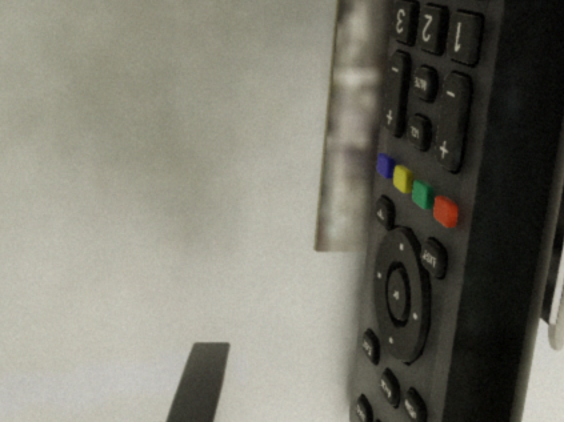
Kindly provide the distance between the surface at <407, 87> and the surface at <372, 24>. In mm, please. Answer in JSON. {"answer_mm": 20}
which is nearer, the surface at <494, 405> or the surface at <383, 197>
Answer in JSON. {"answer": "surface at <494, 405>"}
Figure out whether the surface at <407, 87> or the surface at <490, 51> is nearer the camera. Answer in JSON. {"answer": "surface at <490, 51>"}
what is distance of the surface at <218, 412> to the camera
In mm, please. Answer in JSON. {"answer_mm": 133}
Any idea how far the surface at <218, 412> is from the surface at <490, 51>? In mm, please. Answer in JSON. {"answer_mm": 74}
